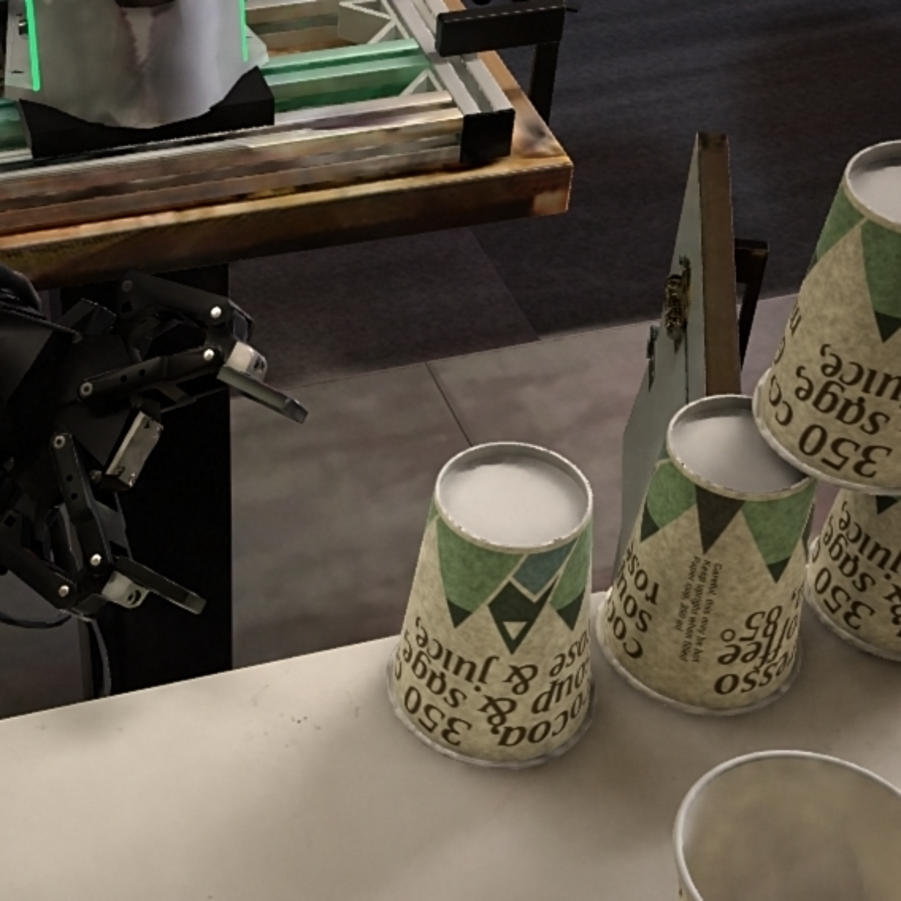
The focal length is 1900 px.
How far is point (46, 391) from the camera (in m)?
0.84
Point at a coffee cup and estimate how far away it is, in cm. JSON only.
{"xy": [460, 636], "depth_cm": 75.3}
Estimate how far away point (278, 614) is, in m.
2.03
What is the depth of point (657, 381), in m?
1.21
